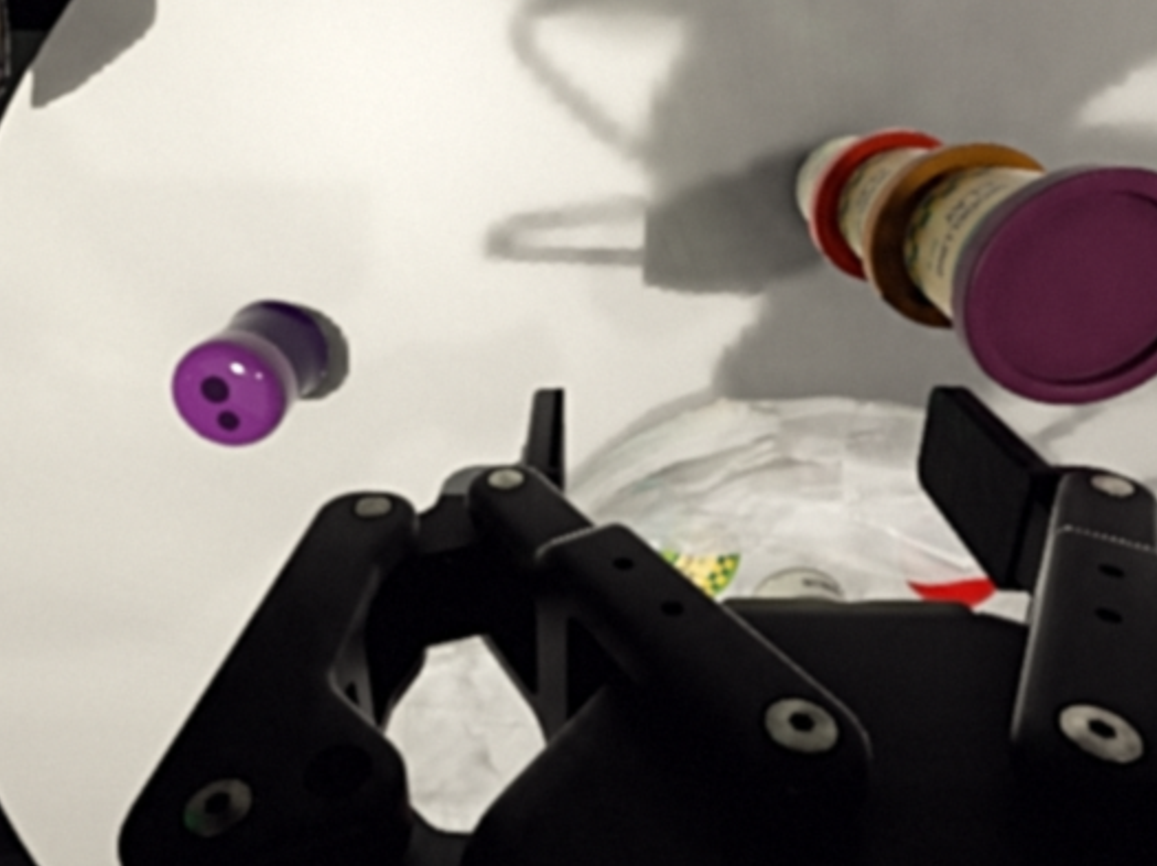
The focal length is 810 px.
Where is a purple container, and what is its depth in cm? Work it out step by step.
Position in the image: (254, 316)
Edge pixels: (247, 304), (323, 378)
Apparent size = sqrt((323 - 247)^2 + (378 - 304)^2) = 106 px
Physical size: about 4.4 cm
Distance = focal length * physical size / apparent size = 810 * 4.4 / 106 = 33.6 cm
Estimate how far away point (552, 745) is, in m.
0.078
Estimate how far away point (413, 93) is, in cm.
31.7
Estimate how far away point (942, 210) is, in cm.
19.8
